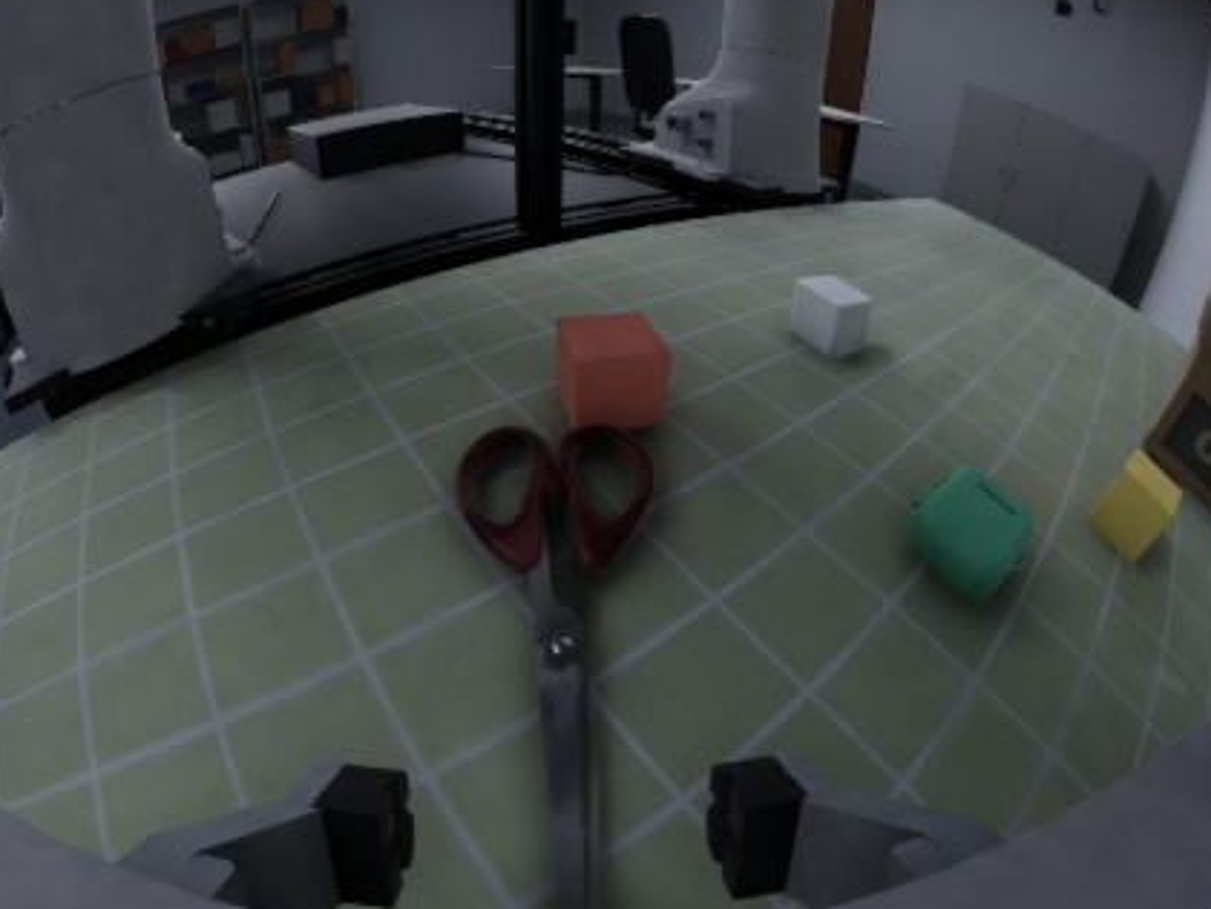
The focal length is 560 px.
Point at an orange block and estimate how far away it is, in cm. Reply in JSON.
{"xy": [611, 355], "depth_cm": 18.9}
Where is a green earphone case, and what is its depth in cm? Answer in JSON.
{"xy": [990, 524], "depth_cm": 15.0}
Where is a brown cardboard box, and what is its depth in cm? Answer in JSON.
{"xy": [1186, 453], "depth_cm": 18.6}
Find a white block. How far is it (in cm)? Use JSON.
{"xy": [818, 314], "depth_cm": 25.4}
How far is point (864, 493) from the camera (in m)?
0.19
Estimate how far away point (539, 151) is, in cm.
40.6
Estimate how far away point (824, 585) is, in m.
0.16
